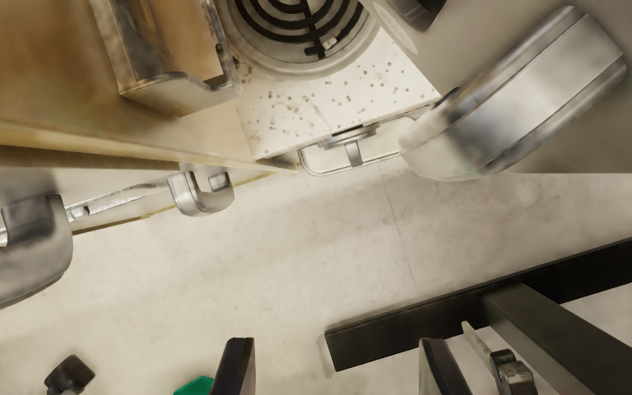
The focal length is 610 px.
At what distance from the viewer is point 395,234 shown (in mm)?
1051

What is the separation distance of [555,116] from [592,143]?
0.044 m

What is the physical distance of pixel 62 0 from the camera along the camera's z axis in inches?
6.99

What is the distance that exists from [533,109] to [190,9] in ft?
1.167

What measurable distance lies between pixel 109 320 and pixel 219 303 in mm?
196

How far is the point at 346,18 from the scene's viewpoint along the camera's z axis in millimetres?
473

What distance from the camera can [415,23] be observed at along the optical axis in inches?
7.89

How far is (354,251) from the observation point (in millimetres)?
1055

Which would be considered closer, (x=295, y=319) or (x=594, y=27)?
(x=594, y=27)

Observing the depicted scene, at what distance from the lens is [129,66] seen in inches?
7.83

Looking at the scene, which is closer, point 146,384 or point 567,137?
point 567,137

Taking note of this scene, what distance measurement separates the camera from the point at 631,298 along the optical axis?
1042 mm

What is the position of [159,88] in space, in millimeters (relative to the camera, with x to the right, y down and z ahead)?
(-53, -37, 207)

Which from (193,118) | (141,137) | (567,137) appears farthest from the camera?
(193,118)

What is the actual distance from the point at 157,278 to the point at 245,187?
22.2 cm

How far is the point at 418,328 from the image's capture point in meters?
1.020

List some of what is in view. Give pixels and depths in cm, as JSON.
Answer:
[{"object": "oven knob", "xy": [352, 155], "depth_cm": 51.7}]

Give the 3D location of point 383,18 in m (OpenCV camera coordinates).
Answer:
(0.025, -0.065, 0.224)
